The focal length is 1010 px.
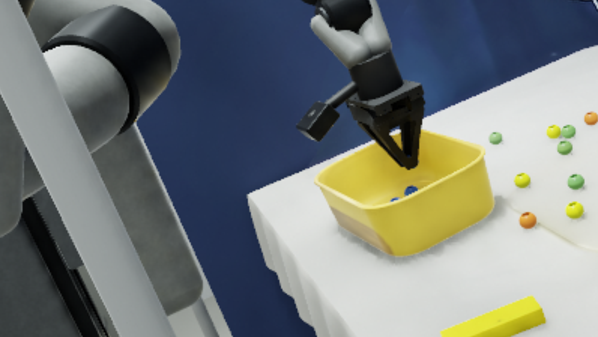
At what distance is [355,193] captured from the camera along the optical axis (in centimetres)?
130.0

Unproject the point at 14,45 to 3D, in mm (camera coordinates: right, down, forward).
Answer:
(-113, -49, 411)

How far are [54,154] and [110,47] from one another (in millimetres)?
348

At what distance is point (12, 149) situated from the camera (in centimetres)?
58.9

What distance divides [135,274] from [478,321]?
19.56 inches

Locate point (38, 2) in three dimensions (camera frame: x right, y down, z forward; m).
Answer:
(-0.200, -0.128, 0.794)

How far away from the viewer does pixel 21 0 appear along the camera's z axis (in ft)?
1.963

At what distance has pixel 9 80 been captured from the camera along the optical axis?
16.29 inches

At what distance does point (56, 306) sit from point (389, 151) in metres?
0.444

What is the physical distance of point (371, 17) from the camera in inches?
46.75

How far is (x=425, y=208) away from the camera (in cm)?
108.3

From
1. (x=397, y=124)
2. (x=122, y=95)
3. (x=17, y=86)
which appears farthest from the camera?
(x=397, y=124)

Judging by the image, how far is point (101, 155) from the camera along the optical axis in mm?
943

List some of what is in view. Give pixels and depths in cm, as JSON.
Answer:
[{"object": "yellow plastic box", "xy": [439, 215], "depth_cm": 109.1}]

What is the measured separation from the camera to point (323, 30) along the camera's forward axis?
1182 mm

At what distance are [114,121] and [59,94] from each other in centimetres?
32.8

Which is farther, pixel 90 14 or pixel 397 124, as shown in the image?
pixel 397 124
